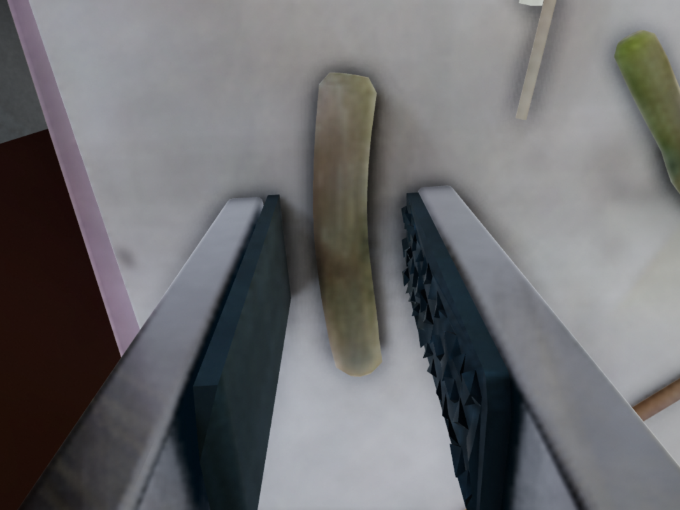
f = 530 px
Question: How far is the spot at (36, 218) from me, looking through this camera?
Answer: The camera is separated from the spot at (36, 218) by 86.6 centimetres.

Question: Which of the thin brown stick at (645, 407) and the spot at (25, 413) is at the greater distance from the camera?
Answer: Measured from the camera, the farther of the thin brown stick at (645, 407) and the spot at (25, 413) is the spot at (25, 413).

Question: depth of the spot at (366, 147)
Answer: The spot at (366, 147) lies at roughly 8.1 centimetres from the camera.

Question: Camera distance of the spot at (327, 215)?
Answer: Along the camera's viewing axis, the spot at (327, 215) is 8.4 centimetres out.

